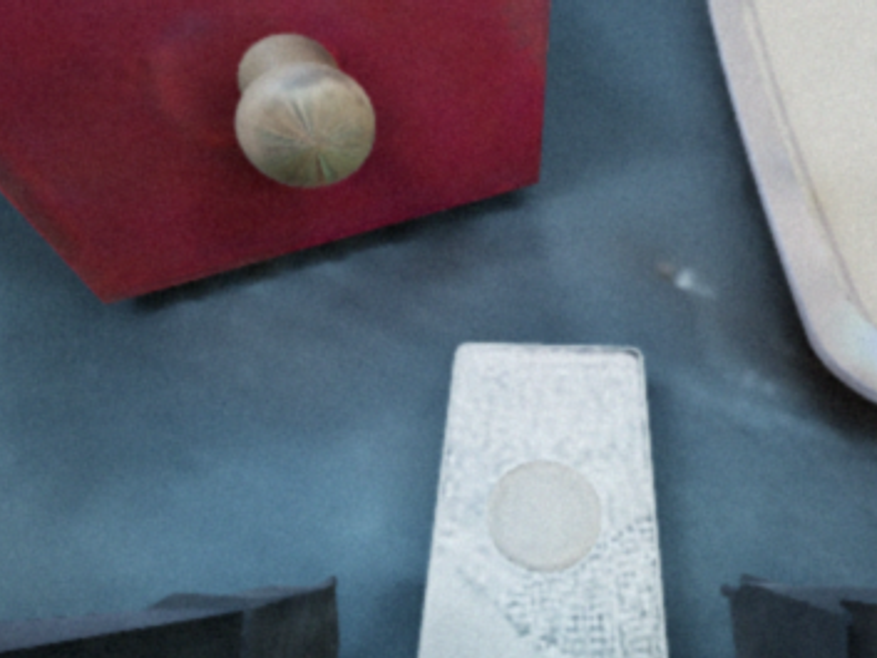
<question>How far left/right, up/down and in/out from the fingertips is point (706, 23)? (Unit: mm)</question>
<answer>66 mm to the right, 153 mm up, 147 mm forward</answer>
<question>You're looking through the wrist camera. How would you move to aim straight at point (16, 515)? (Unit: mm)</question>
<answer>101 mm to the left, 7 mm up</answer>
<question>Forward gap along the approach axis between gripper tips and point (16, 515)? (Unit: mm)</question>
<answer>21 mm</answer>
